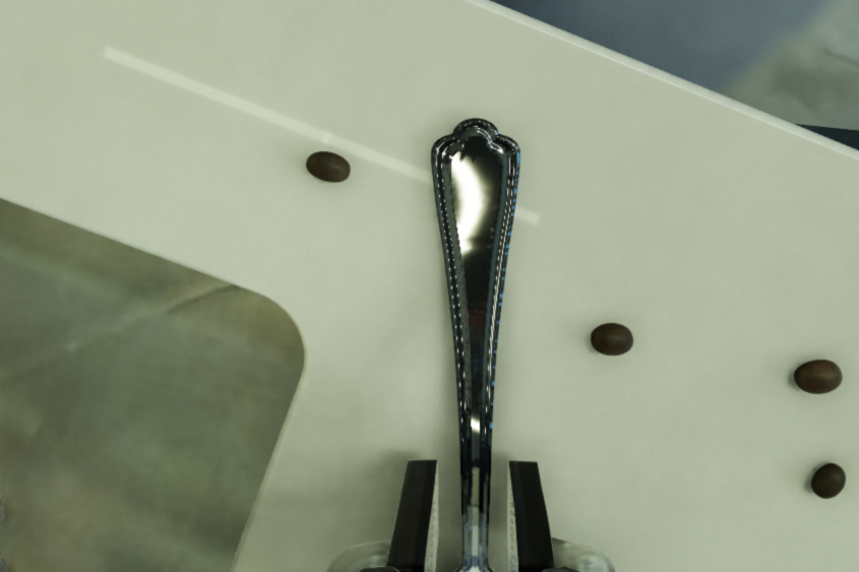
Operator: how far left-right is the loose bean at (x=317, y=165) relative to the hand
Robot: The lateral shift required before the jaws line up with the loose bean at (x=317, y=165) is 35 mm to the left.
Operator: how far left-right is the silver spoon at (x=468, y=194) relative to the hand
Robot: The lateral shift required before the jaws line up with the silver spoon at (x=468, y=194) is 1 mm to the left.
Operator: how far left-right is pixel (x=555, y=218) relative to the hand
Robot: The lateral shift required before the jaws line up with pixel (x=555, y=218) is 20 mm to the right.
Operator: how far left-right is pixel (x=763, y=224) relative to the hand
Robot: The lateral shift required before the jaws line up with pixel (x=763, y=224) is 70 mm to the right.
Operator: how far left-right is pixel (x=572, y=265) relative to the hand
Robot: The lateral shift required before the jaws line up with pixel (x=572, y=265) is 24 mm to the right.
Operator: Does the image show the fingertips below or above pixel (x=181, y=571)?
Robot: In the image, the fingertips are above pixel (x=181, y=571).
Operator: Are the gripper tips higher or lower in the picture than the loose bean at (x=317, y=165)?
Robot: The gripper tips are lower in the picture.
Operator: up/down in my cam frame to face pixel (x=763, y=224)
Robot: Going by the hand-eye camera, the hand must shift toward pixel (x=763, y=224) up.
